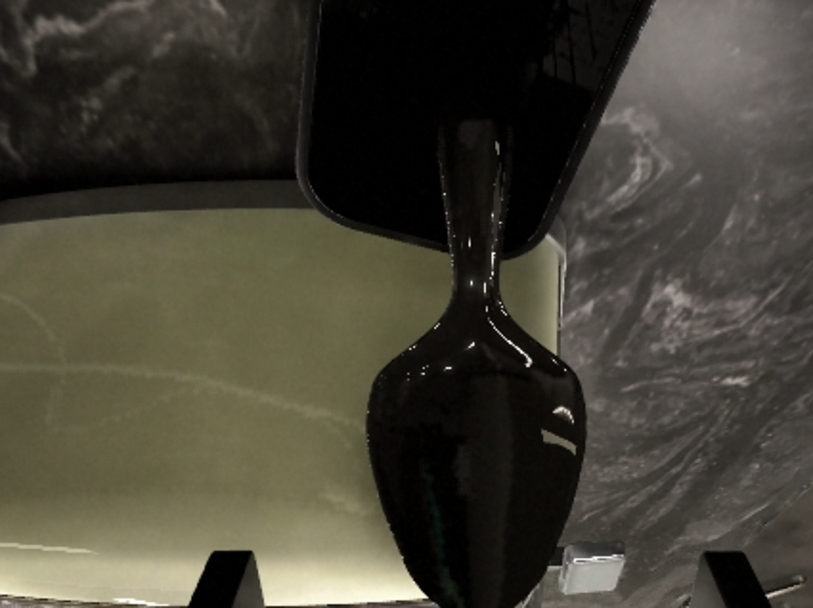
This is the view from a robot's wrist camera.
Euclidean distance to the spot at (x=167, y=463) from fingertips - 12 centimeters
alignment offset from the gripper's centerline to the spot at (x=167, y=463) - 9 centimeters left, 3 centimeters down
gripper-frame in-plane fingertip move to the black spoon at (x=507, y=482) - 1 centimeter to the right and 2 centimeters down
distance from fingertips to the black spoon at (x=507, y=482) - 5 centimeters
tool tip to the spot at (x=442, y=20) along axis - 8 centimeters
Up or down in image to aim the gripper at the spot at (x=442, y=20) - up
